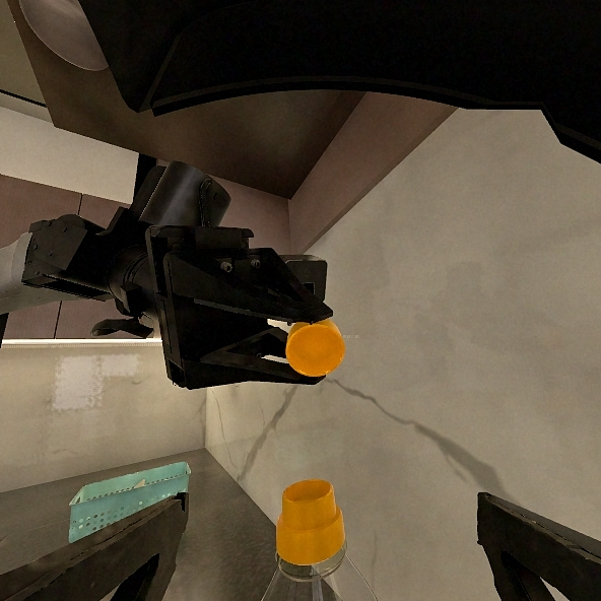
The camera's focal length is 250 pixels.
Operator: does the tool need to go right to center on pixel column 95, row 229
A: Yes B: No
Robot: B
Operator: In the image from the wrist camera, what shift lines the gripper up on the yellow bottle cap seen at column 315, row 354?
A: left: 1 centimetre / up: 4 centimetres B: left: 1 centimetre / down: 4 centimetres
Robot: A
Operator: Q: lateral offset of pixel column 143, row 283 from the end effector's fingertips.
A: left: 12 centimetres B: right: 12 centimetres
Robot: A
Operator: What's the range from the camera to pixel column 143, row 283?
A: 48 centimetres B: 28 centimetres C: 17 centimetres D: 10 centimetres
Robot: C
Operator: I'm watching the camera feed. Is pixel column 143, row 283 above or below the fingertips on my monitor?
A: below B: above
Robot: B
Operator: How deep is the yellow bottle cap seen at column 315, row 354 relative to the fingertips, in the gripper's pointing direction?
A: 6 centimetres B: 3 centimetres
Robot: A
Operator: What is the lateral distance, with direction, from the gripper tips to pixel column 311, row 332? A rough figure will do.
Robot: left: 1 centimetre
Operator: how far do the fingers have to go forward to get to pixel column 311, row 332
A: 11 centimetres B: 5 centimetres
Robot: B
